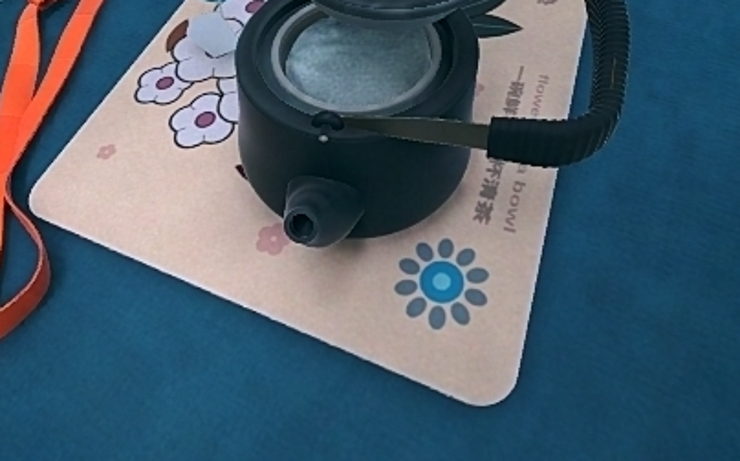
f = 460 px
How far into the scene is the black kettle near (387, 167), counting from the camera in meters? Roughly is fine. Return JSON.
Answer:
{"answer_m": 0.14}
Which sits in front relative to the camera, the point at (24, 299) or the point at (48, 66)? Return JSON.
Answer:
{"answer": "point at (24, 299)"}
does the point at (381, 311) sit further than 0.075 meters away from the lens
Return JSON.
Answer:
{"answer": true}
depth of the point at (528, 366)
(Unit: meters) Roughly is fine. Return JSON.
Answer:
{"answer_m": 0.17}
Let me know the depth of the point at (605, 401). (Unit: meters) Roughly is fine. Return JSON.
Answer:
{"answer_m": 0.17}
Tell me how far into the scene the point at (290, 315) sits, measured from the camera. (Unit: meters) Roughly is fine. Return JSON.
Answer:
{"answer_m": 0.17}
